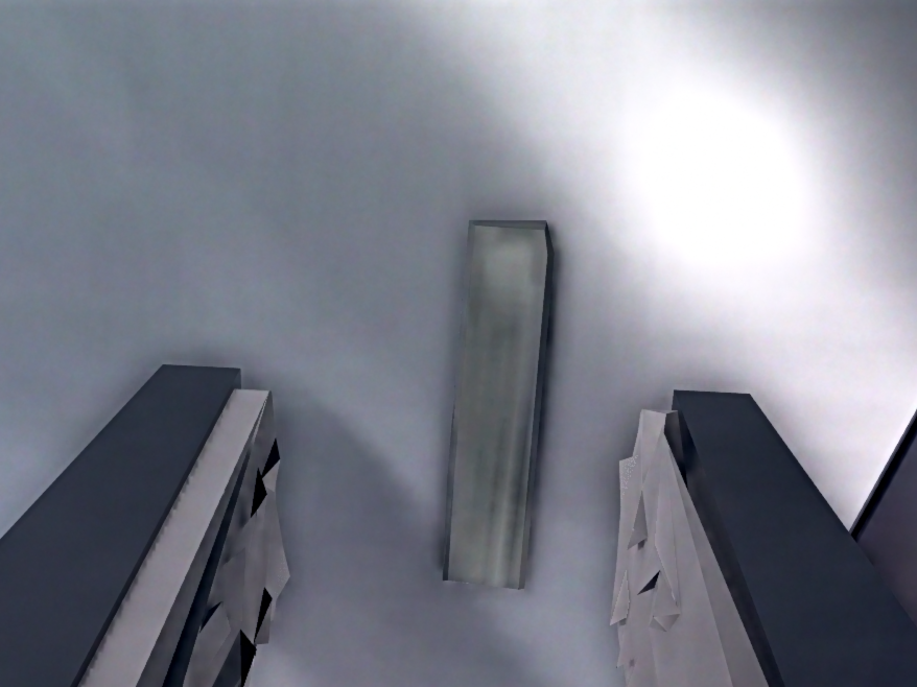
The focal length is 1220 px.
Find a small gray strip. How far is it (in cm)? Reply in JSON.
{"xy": [484, 412], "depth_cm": 7.8}
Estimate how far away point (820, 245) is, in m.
0.077
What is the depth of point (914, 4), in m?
0.073
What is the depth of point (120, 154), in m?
0.075
